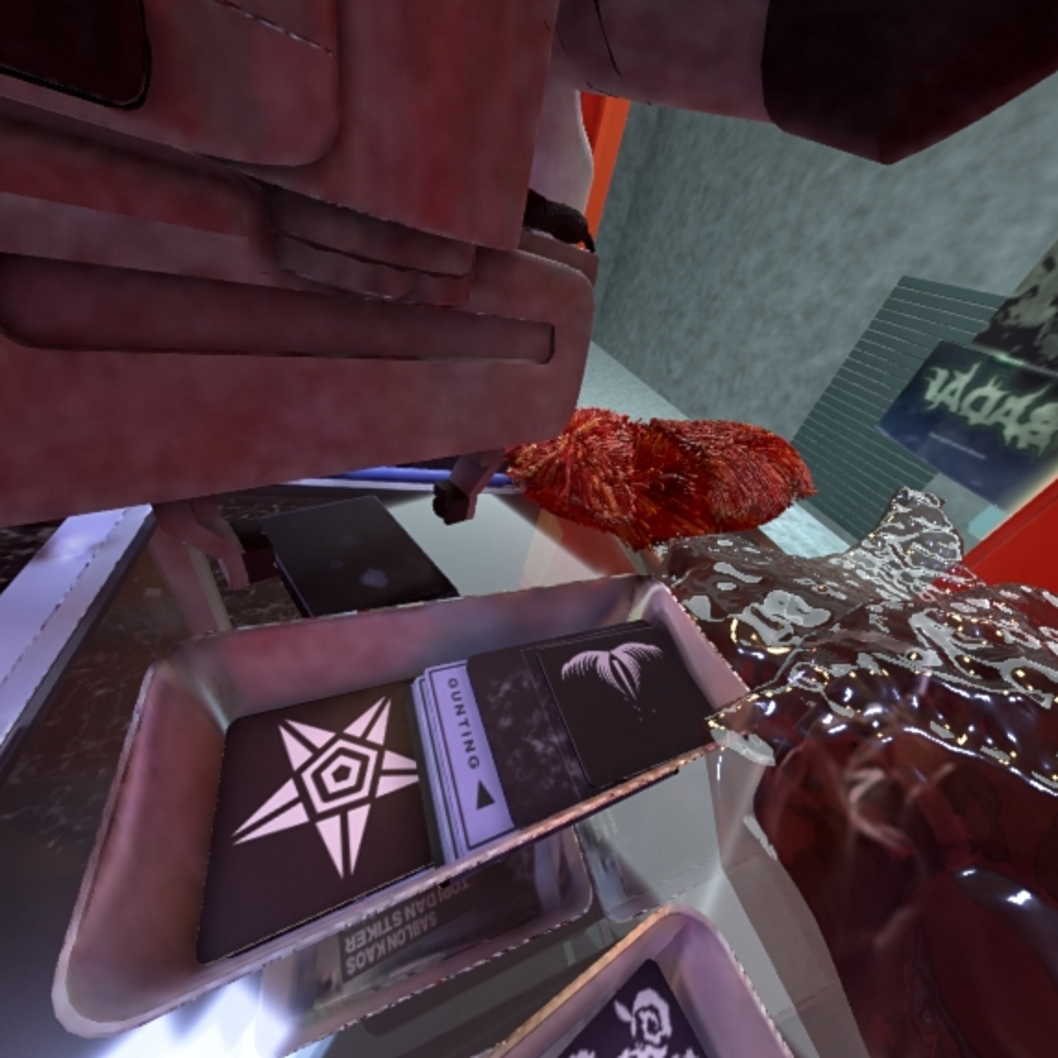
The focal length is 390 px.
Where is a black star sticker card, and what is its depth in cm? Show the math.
Location: (291, 785)
Edge pixels: (281, 709), (326, 911)
Size in pixels = √((326 - 281)² + (911 - 709)²) = 207 px
Real size ≈ 6.5 cm
Depth = focal length · real size / size in pixels = 390 · 6.5 / 207 = 12.2 cm
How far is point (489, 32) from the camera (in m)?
0.072
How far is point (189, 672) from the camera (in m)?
0.121
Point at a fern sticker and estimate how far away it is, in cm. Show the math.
Location: (629, 677)
Edge pixels: (605, 634), (657, 765)
Size in pixels = √((657 - 605)² + (765 - 634)²) = 141 px
Real size ≈ 5.8 cm
Depth = focal length · real size / size in pixels = 390 · 5.8 / 141 = 16.0 cm
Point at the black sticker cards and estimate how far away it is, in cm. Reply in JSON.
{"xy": [491, 720], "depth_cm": 14.3}
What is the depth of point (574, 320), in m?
0.163
